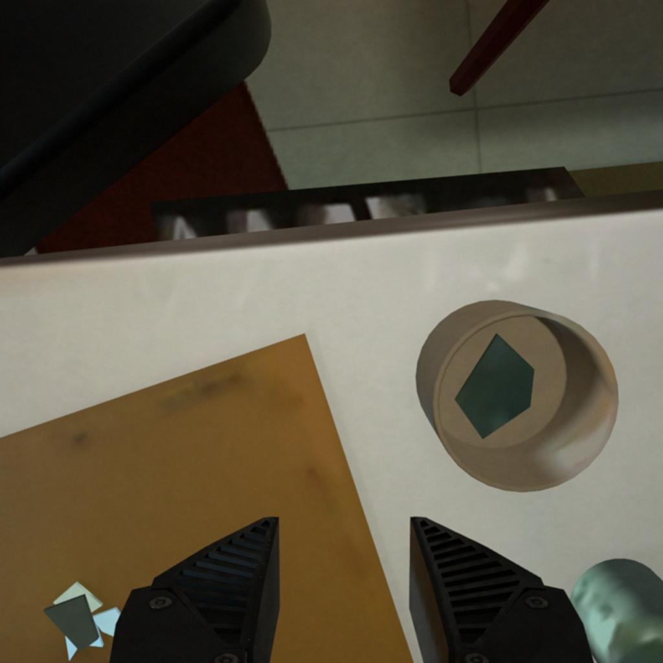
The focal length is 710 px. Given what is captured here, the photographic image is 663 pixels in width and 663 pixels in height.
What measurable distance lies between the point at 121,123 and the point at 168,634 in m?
0.662

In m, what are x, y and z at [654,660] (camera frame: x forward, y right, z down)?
(0.214, 0.098, 0.100)

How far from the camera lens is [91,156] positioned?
0.740 metres

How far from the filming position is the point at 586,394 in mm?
241

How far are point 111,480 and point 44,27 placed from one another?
540 millimetres

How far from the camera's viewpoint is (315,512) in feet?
0.883

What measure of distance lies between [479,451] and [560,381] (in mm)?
40

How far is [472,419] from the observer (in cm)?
26.2

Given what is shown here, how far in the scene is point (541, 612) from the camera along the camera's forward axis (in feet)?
0.485

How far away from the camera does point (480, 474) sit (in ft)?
0.730

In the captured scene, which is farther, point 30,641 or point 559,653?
point 30,641

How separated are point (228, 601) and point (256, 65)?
2.624ft

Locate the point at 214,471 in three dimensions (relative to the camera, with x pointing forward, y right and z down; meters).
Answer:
(0.267, -0.044, 0.053)

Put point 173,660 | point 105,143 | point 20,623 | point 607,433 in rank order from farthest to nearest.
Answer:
point 105,143
point 20,623
point 607,433
point 173,660

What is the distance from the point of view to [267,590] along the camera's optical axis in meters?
0.167

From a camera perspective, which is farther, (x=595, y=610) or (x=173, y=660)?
(x=595, y=610)

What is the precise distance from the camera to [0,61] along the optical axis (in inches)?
25.73
